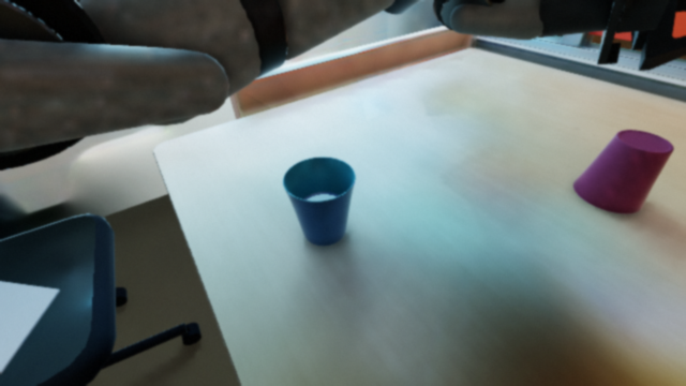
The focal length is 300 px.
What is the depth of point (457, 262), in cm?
32.9
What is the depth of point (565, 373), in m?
0.244
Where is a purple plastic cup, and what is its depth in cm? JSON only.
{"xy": [615, 184], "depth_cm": 36.2}
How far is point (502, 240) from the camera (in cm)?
34.9
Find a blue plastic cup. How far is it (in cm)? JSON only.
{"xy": [328, 211], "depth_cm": 30.4}
